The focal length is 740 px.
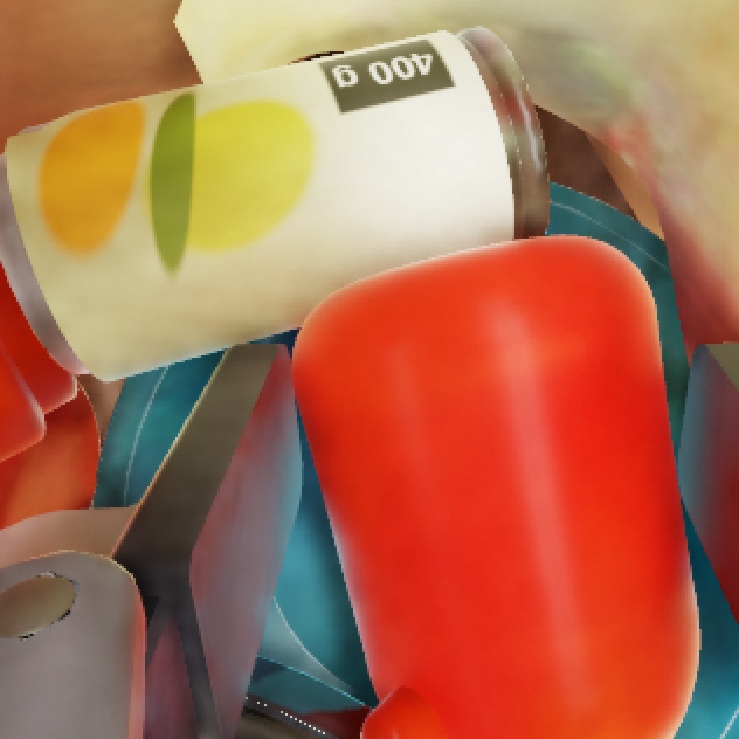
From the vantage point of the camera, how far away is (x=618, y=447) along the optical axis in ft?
0.23

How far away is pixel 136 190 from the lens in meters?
0.07

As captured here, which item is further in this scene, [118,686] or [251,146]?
[251,146]

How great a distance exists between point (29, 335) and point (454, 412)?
0.05 m

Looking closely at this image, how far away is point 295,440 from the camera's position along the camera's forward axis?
0.304ft

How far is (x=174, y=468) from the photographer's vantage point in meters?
0.07

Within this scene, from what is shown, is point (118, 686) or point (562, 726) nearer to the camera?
point (118, 686)

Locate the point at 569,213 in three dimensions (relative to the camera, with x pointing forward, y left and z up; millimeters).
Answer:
(106, -30, 23)

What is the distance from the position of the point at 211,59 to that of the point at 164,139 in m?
0.02

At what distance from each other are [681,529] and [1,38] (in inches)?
3.58

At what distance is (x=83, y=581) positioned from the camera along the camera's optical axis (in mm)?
50

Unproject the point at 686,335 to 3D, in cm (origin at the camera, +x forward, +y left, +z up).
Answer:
(10.3, -4.6, 0.5)

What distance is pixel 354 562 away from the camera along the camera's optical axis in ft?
0.26

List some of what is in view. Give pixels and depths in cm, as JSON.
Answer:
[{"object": "toy fruit tin", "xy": [417, 122], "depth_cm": 7.6}]

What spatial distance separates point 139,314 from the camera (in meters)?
0.08

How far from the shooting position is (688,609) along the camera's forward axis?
76 mm

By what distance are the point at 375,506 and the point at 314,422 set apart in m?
0.01

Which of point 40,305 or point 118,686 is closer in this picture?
point 118,686
